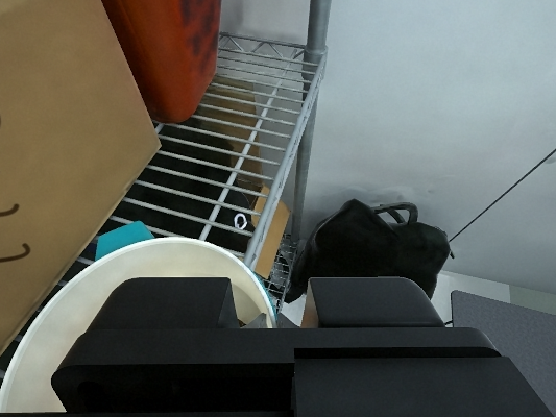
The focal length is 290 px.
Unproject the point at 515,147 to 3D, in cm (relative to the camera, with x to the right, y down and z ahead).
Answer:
(44.3, -11.5, 52.9)

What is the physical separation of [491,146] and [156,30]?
593 millimetres

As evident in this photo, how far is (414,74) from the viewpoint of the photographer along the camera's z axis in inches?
18.04

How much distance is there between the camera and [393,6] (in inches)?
15.22

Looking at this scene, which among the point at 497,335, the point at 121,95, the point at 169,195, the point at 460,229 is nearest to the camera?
the point at 121,95

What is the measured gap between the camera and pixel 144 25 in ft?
0.714

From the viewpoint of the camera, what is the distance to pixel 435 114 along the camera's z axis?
509 millimetres

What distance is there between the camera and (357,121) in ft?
1.841

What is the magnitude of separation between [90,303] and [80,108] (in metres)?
0.127

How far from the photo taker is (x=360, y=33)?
0.425m

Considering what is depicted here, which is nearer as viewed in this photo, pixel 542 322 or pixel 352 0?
pixel 352 0

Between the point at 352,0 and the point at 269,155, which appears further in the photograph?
the point at 269,155

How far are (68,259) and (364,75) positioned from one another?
48.1 cm

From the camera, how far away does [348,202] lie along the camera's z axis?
66.8 centimetres

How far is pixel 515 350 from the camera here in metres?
0.859

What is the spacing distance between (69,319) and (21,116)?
4.59 inches

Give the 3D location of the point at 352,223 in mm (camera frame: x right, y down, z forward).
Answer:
(163, 31, 632)

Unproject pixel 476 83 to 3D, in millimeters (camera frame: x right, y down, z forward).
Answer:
(316, -200, 449)

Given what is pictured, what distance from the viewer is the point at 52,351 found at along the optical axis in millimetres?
156

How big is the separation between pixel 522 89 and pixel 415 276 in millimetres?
410

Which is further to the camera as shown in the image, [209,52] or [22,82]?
[209,52]

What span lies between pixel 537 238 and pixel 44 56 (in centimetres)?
99.3

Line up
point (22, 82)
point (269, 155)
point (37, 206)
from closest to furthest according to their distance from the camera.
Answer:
1. point (22, 82)
2. point (37, 206)
3. point (269, 155)
